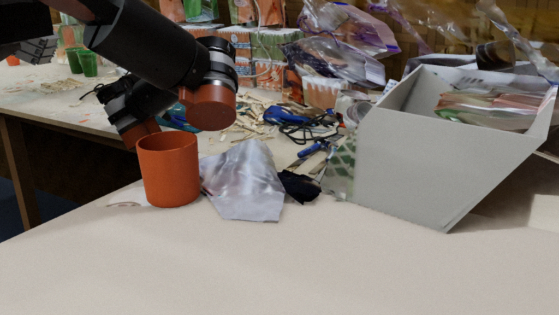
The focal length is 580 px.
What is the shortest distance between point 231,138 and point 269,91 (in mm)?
402

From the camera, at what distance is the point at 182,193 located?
1019 millimetres

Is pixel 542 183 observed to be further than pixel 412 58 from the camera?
No

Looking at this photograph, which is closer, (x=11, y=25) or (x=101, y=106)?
(x=11, y=25)

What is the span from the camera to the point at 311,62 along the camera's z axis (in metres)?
1.50

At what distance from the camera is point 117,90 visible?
3.799 ft

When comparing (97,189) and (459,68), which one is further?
(97,189)

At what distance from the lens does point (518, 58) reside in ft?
4.63

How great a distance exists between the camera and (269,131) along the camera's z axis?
4.494ft

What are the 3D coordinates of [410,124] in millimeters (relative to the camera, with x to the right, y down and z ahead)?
(228, -57, 1010)

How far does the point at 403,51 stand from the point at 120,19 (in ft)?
3.06

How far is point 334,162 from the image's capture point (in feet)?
3.50

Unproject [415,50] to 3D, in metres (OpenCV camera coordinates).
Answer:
(0.365, -0.287, 1.559)

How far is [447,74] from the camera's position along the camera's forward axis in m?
1.31

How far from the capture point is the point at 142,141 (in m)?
1.05

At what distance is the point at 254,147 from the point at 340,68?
15.66 inches

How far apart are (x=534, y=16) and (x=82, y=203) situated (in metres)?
2.17
